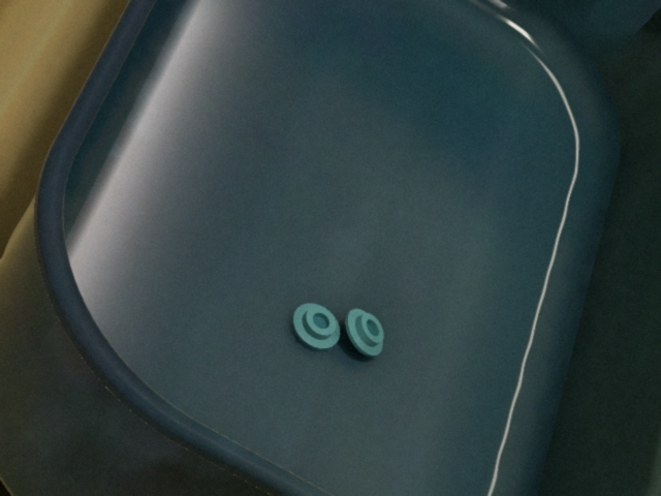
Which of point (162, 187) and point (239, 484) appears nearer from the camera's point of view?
point (239, 484)

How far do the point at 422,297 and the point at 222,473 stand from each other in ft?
0.406

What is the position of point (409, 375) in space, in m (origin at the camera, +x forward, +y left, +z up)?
(0.450, -0.018, -0.029)

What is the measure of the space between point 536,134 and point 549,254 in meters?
0.038

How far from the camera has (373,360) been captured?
448 millimetres

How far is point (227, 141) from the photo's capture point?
0.463 m

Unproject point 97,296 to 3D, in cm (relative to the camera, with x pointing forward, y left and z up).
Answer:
(42.2, 4.9, -1.0)

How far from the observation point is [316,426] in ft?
1.412

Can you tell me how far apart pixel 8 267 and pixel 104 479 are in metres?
0.046

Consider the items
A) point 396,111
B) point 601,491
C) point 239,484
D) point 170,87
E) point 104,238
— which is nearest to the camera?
point 239,484

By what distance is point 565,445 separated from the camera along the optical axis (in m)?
0.437

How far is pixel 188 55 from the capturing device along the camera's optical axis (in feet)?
1.550

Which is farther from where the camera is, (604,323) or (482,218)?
(482,218)

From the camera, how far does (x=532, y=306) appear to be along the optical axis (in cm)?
48.0

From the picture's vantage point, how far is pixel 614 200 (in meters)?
0.497

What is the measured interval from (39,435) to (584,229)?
180mm

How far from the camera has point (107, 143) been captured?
1.464ft
